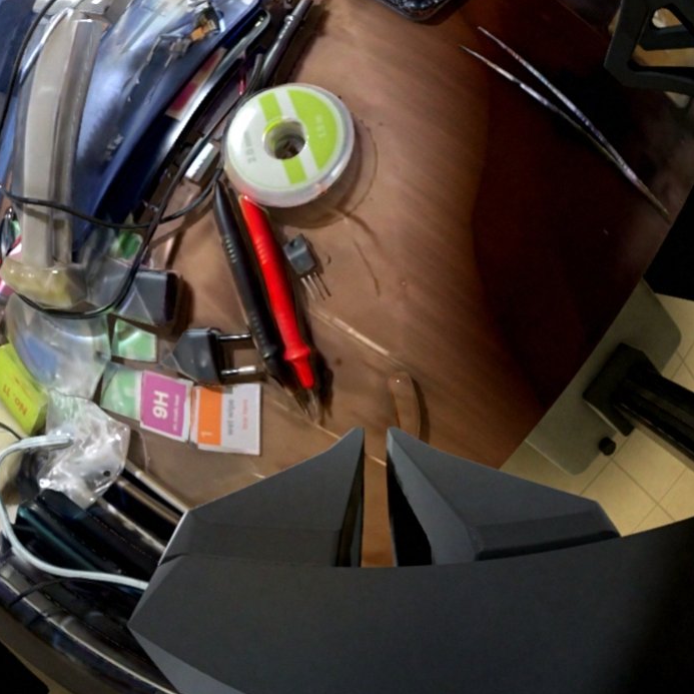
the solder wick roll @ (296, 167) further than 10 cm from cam yes
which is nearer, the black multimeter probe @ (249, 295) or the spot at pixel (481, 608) the spot at pixel (481, 608)
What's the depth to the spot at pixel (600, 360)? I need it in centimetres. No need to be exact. roughly 72 cm
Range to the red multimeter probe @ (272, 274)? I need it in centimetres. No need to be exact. roughly 17 cm
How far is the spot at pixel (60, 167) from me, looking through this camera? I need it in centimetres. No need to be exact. roughly 13 cm
